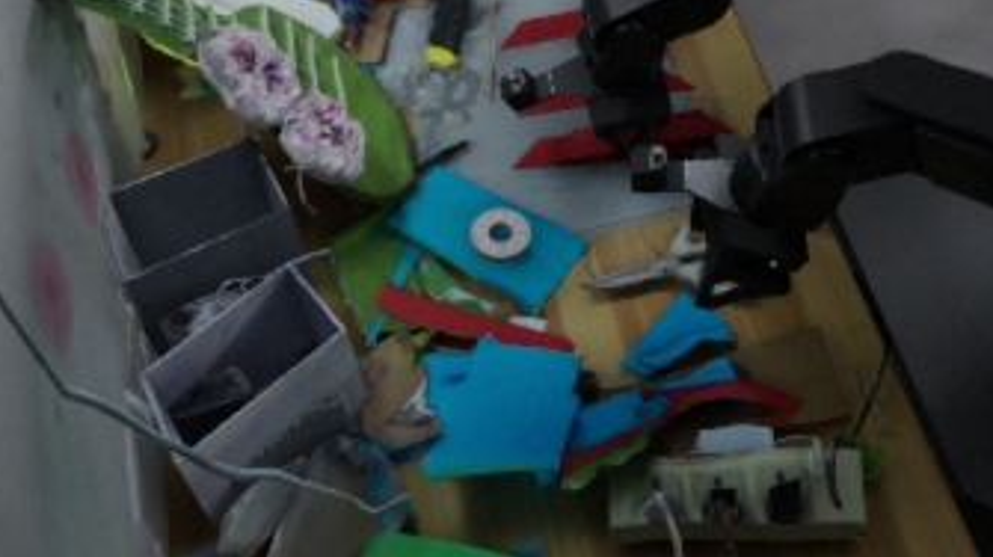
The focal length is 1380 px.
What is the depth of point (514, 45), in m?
1.354
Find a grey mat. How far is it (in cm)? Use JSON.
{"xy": [449, 96], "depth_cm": 132.8}
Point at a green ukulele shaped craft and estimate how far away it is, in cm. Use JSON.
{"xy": [283, 75], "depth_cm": 112.9}
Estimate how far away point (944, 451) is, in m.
1.536
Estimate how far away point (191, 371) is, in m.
1.075
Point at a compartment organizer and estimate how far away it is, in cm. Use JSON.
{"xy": [197, 229], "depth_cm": 121.5}
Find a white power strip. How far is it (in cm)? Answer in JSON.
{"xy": [760, 505], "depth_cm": 101.7}
